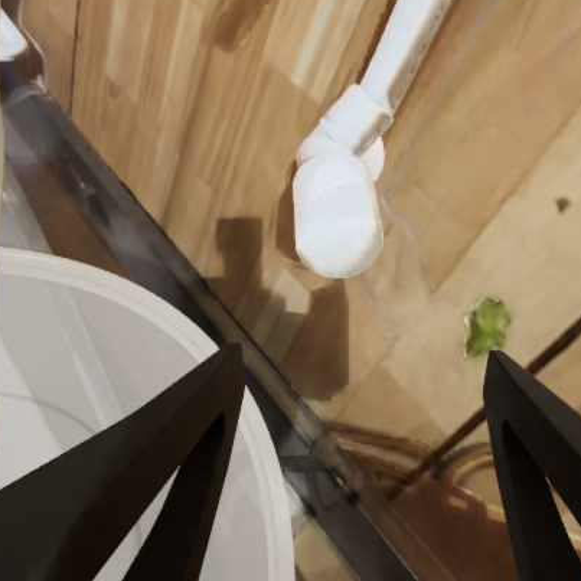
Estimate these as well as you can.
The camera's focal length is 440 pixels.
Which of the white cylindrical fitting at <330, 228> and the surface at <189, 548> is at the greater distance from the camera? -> The white cylindrical fitting at <330, 228>.
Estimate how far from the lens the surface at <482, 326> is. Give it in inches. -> Approx. 9.3 in.
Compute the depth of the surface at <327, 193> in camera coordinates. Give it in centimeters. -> Approx. 17.1 cm.
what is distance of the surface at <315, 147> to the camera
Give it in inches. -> Approx. 7.8 in.
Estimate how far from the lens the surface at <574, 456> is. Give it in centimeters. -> Approx. 6.4 cm.
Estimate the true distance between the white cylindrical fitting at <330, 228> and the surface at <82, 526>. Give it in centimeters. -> Approx. 12.1 cm.
